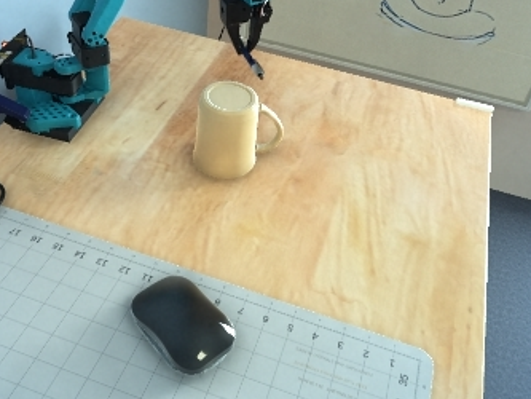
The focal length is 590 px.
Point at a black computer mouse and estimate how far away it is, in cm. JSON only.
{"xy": [195, 342], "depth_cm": 51.4}
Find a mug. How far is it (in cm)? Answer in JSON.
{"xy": [219, 126], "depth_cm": 67.2}
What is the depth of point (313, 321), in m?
0.582
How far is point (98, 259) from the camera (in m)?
0.607
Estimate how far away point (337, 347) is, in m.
0.564
